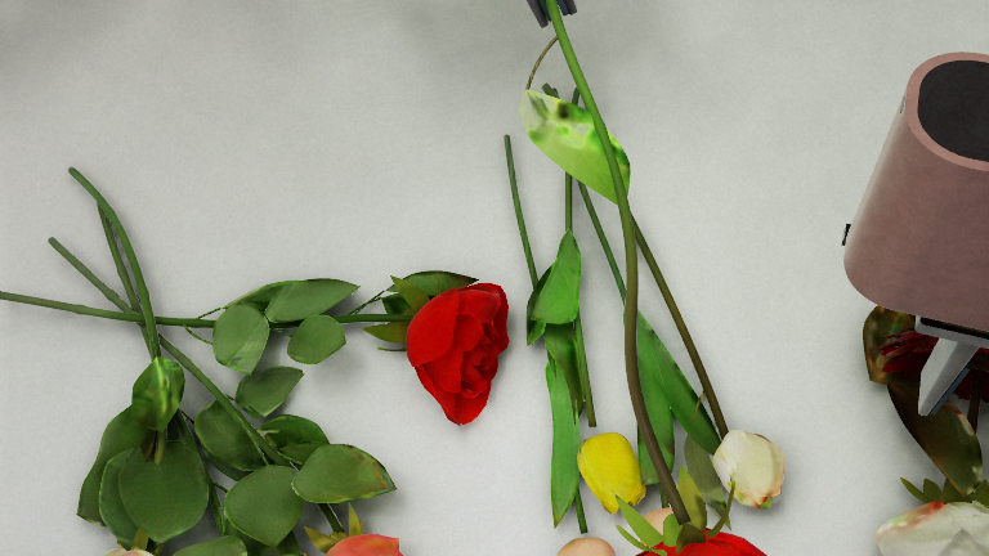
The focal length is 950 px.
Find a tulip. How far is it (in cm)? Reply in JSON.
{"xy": [558, 288], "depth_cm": 54.6}
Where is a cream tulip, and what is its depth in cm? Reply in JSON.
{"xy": [755, 480], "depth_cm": 48.5}
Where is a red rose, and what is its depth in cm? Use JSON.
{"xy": [593, 161], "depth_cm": 42.5}
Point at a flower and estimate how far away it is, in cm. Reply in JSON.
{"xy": [563, 489], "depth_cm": 51.6}
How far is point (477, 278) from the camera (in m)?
0.584
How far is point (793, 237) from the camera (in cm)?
56.5
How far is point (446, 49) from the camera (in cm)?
65.5
